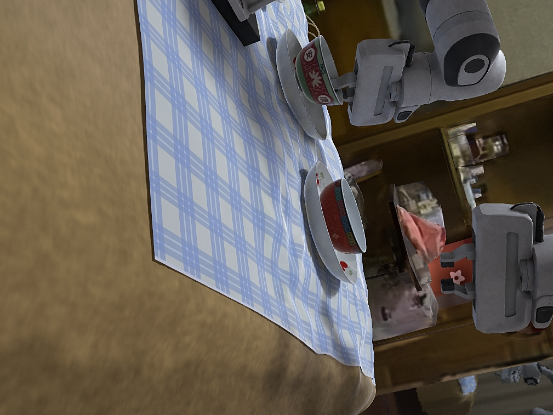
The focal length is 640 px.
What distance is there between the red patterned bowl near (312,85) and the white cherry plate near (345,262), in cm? 28.2cm
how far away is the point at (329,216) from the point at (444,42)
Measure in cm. 33.9cm
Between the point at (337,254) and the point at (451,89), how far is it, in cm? 33.9cm
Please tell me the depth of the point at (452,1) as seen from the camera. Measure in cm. 99.5cm
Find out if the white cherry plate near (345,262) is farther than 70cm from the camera yes
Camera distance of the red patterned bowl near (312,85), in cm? 100.3cm
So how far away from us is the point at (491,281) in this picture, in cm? 89.2cm
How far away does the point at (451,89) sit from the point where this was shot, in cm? 106.3cm
